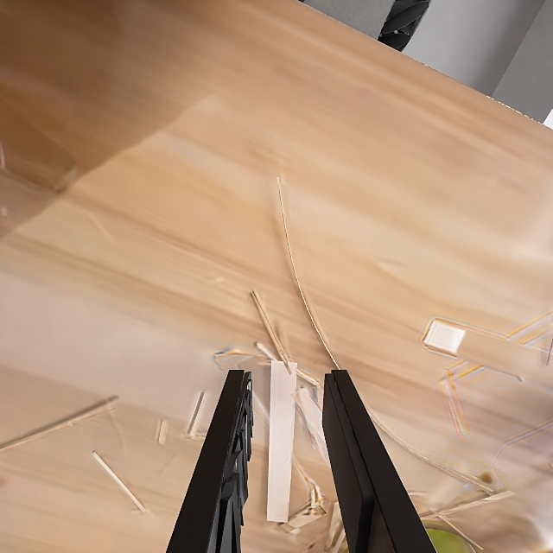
Question: Relative to the gripper, where exactly is the pale flat strip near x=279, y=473: left/right, above/below, ahead/behind? (Unit: cm)
Answer: 0.3cm left / 6.5cm down / 1.5cm forward

Question: Based on the wrist camera, what up or down move of the end effector aligns it with pixel x=286, y=492? (Unit: cm)
Answer: 8.1cm down

Question: I want to touch pixel x=276, y=402. How should I move, in my own frame? (Unit: cm)
Answer: 0.5cm left / 1.6cm down / 1.5cm forward

Question: What forward advance puts the fingertips level with pixel x=286, y=492? (Unit: cm)
Answer: around 1.6cm

